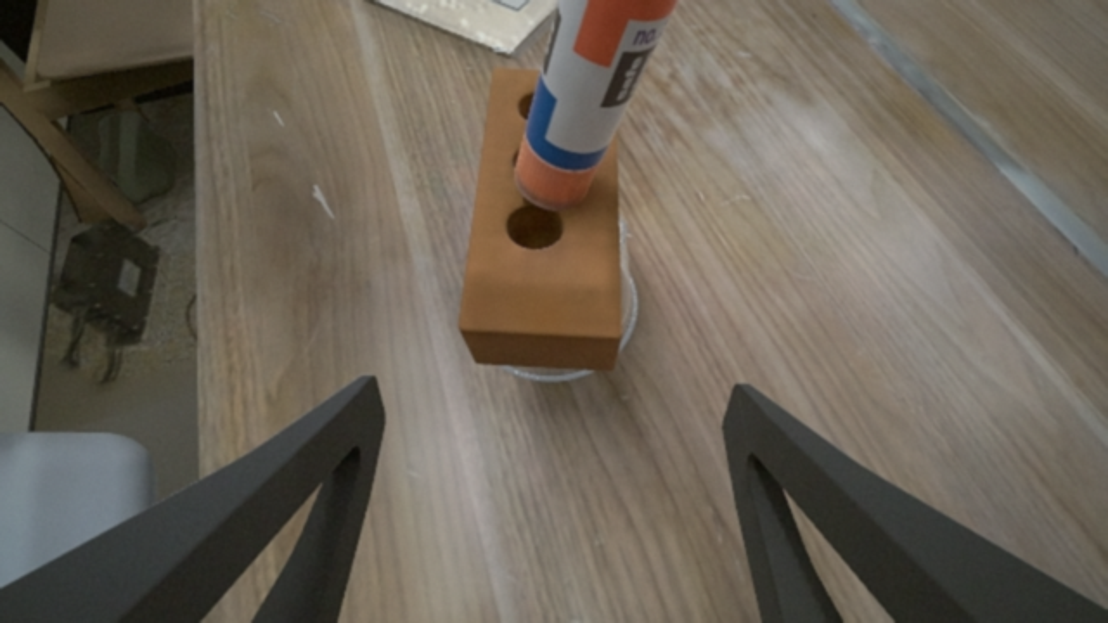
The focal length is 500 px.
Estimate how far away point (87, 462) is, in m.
0.40
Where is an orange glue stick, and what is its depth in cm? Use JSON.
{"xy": [599, 96], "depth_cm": 12.7}
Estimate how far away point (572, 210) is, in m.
0.17
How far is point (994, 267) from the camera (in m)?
0.27
